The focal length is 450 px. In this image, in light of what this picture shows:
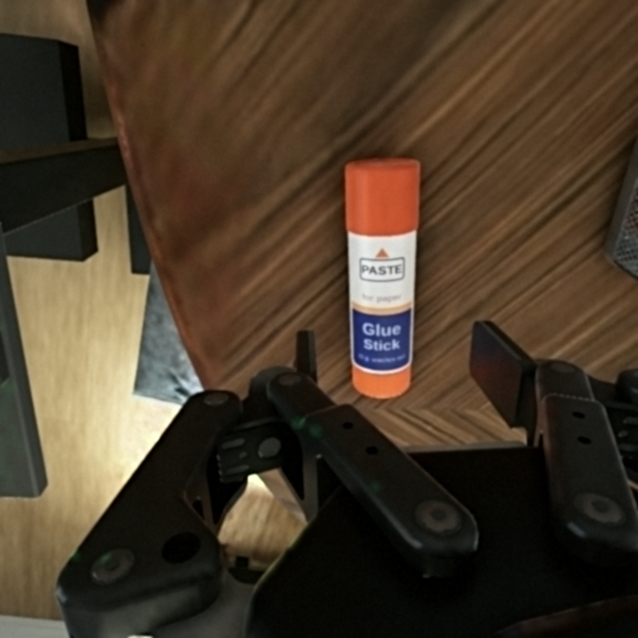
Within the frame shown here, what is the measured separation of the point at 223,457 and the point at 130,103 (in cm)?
13.8

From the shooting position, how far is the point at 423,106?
6.92 inches

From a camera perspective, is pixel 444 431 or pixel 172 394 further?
pixel 172 394

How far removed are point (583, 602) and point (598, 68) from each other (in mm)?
188

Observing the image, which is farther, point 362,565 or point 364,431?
point 364,431

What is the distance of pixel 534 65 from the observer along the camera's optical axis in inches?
6.77

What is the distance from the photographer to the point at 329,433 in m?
0.090

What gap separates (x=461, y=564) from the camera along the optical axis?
6.5cm

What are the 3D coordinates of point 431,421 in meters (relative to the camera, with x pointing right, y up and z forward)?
(0.059, -0.054, 0.238)

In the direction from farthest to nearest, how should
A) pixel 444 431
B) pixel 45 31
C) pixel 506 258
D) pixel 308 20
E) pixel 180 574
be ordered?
pixel 45 31 → pixel 444 431 → pixel 506 258 → pixel 308 20 → pixel 180 574

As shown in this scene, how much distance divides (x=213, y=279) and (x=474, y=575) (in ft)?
0.525

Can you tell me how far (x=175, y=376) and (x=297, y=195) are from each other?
2.291 ft

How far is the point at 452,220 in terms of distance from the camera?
19.5 cm

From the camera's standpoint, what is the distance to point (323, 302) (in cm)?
20.7

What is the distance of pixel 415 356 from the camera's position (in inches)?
8.71

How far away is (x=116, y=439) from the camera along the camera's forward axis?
1481mm

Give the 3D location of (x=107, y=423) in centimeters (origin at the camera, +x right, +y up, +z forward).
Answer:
(-67.9, -33.4, 145.4)
